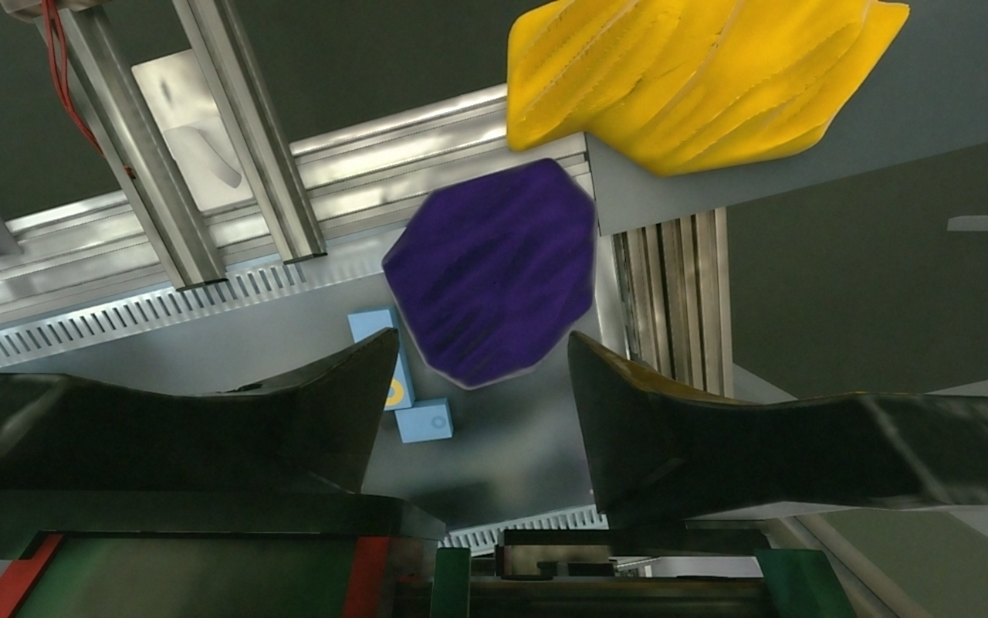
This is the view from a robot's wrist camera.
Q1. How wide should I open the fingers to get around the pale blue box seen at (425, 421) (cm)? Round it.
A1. Something like 6 cm.

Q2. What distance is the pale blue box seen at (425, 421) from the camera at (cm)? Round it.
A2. 33 cm.

